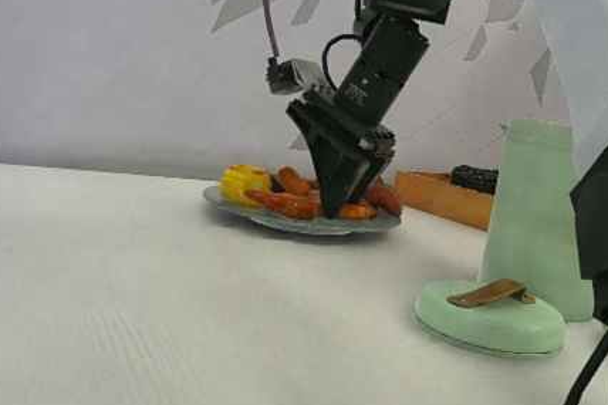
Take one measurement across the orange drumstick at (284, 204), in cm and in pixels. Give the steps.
Real span ≈ 7.2 cm
Opposite edges: (245, 197), (316, 211)
Span in the image = sqrt((316 - 245)^2 + (211 - 197)^2) = 72 px
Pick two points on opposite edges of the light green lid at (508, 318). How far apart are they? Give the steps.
Real span ≈ 10.5 cm
Opposite edges: (416, 305), (565, 326)
Span in the image = sqrt((565 - 416)^2 + (326 - 305)^2) = 150 px
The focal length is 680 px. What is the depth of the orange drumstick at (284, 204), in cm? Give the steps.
Depth = focal length * real span / span in the image = 680 * 7.2 / 72 = 68.0 cm
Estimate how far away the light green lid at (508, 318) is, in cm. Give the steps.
Depth = focal length * real span / span in the image = 680 * 10.5 / 150 = 47.6 cm
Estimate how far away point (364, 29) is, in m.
0.724
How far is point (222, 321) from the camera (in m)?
0.434
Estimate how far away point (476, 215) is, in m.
0.915
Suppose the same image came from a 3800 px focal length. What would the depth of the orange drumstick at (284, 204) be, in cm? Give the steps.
Depth = focal length * real span / span in the image = 3800 * 7.2 / 72 = 380.0 cm
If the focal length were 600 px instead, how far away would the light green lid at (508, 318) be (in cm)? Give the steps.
Depth = focal length * real span / span in the image = 600 * 10.5 / 150 = 42.0 cm
